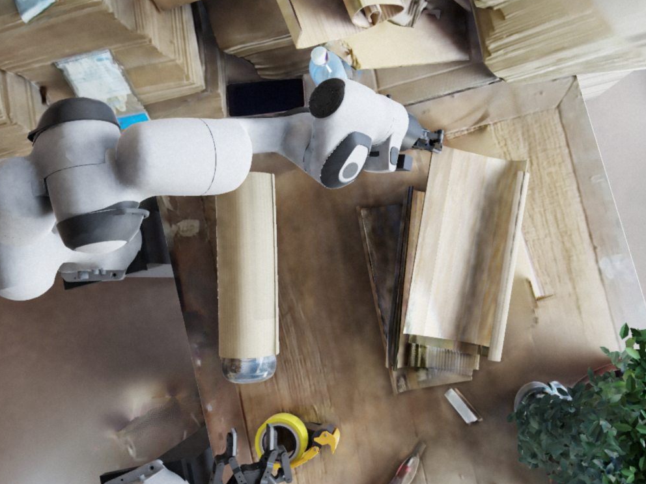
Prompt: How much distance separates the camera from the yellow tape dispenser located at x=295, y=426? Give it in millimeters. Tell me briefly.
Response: 1220 mm, roughly.

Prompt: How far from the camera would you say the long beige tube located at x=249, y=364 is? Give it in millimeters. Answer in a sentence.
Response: It's 1177 mm away.

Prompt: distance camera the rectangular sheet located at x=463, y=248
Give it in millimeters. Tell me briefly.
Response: 1186 mm.

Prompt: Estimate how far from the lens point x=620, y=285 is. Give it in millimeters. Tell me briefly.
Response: 1180 mm.

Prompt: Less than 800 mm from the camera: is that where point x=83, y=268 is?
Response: No

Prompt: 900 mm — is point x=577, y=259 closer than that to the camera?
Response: No

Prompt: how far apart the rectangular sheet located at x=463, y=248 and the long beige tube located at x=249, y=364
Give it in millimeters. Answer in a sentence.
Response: It's about 506 mm.

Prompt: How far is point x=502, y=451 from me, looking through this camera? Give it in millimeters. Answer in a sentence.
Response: It's roughly 1198 mm from the lens.

